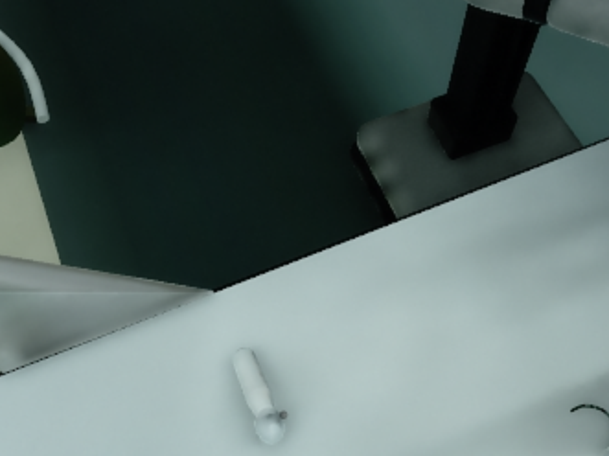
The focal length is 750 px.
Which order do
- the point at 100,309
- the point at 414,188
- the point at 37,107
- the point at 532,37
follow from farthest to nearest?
1. the point at 414,188
2. the point at 37,107
3. the point at 532,37
4. the point at 100,309

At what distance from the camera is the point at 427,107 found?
1832 millimetres

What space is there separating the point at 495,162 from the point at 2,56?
3.744ft

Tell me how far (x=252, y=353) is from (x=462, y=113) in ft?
3.079

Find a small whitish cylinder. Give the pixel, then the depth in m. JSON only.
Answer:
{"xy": [243, 366], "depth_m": 0.911}

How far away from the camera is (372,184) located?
6.027 ft

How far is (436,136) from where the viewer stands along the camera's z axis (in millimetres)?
1777

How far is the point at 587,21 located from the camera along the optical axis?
687 mm

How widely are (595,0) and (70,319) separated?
683mm

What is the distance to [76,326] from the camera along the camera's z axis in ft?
3.087

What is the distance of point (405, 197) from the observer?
1.712 meters

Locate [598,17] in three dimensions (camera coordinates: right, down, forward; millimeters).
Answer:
(259, -185, 680)

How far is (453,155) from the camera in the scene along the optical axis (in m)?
1.736

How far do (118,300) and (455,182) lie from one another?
0.993 metres

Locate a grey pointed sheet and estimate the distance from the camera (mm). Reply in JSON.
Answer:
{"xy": [41, 296], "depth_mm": 894}

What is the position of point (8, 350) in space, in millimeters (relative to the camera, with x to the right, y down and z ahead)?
(-374, 154, 922)

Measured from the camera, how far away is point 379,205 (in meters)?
1.819

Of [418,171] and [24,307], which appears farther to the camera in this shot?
[418,171]

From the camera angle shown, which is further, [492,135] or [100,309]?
[492,135]
